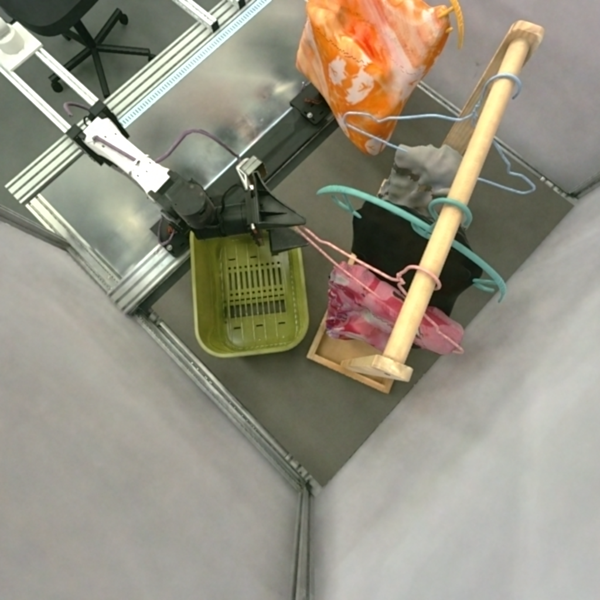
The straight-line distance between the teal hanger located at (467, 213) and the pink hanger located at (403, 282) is 5in.
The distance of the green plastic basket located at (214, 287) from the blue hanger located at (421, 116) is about 26in.
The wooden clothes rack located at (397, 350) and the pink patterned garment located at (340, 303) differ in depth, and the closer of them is the wooden clothes rack.
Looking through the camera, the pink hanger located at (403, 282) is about 21in away.
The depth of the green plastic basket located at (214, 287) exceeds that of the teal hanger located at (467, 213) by 21in.
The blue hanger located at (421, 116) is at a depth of 24in.
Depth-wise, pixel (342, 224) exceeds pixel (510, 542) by 30in.
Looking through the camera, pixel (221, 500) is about 24in away.
